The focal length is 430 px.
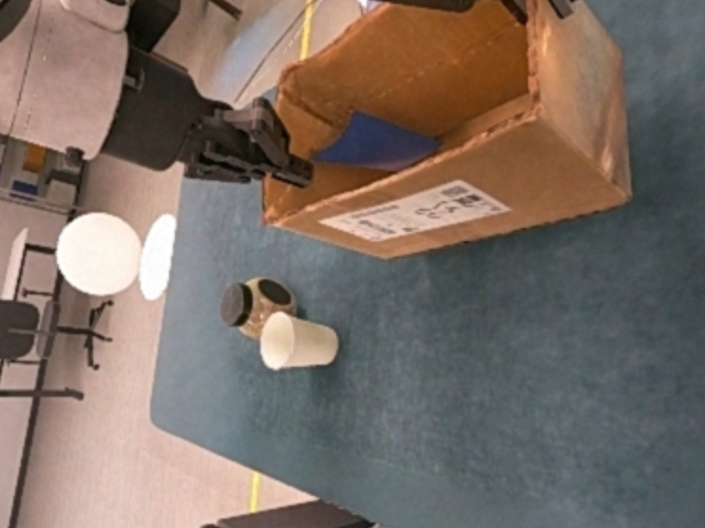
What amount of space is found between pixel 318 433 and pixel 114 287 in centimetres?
181.6

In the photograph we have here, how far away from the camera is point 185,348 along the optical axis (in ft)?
3.04

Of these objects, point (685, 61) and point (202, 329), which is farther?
point (202, 329)

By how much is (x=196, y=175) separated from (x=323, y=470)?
1.337ft

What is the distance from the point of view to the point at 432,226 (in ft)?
1.21

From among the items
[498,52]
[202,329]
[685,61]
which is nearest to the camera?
[498,52]

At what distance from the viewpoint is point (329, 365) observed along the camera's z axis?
59.6 centimetres

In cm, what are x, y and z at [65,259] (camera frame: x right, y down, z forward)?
(-131.1, -1.9, 188.7)

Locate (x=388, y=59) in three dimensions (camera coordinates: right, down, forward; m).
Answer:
(0.026, -0.164, 0.357)

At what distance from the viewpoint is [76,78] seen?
239 mm

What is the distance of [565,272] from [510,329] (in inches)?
2.85

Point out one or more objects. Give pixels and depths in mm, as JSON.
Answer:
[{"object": "white paper cup", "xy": [303, 339], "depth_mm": 542}]

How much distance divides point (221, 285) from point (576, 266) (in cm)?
66.1

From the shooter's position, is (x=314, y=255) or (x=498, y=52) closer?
(x=498, y=52)

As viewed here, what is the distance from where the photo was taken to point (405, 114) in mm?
424

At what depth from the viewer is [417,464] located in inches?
18.49

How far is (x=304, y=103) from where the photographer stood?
41.2 cm

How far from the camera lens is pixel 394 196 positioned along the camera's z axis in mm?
297
